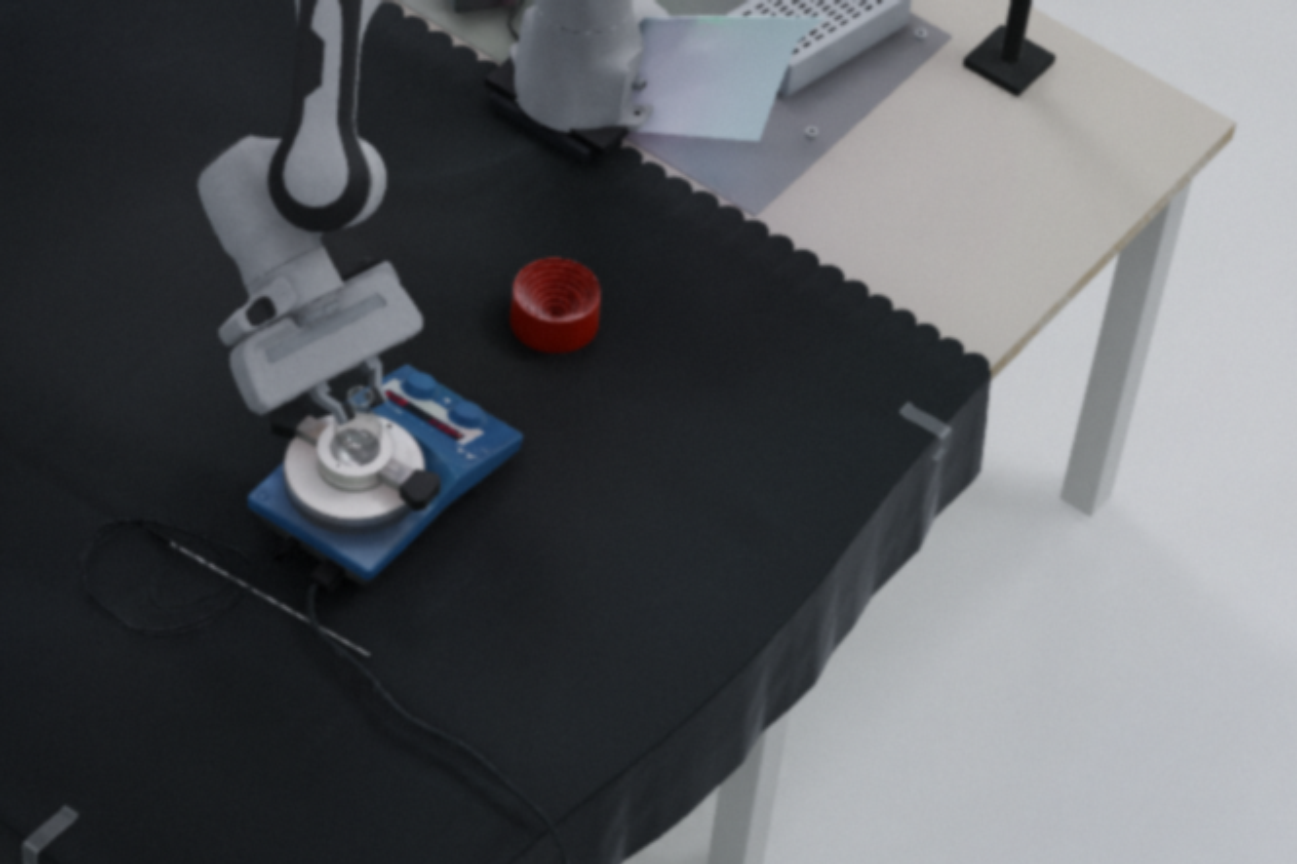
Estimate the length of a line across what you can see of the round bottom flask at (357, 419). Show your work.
Real size ≈ 7.2 cm
Endpoints: (357, 386), (357, 454)
Size in pixels = 454 - 386 = 68 px
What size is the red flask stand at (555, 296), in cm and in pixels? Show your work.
Real size ≈ 11.0 cm
Endpoints: (551, 352), (558, 257)
Size in pixels = √((558 - 551)² + (352 - 257)²) = 95 px
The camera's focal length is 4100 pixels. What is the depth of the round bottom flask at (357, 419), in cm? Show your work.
Distance = focal length × real size / size in pixels = 4100 × 7.2 / 68 = 434.1 cm
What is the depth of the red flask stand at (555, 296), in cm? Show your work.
Distance = focal length × real size / size in pixels = 4100 × 11.0 / 95 = 474.7 cm
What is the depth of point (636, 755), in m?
4.109
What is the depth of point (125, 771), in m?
4.035
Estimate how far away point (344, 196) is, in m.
3.997
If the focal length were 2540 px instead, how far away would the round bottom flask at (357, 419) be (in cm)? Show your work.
Distance = focal length × real size / size in pixels = 2540 × 7.2 / 68 = 268.9 cm
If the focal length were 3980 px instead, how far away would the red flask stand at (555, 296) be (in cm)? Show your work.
Distance = focal length × real size / size in pixels = 3980 × 11.0 / 95 = 460.8 cm
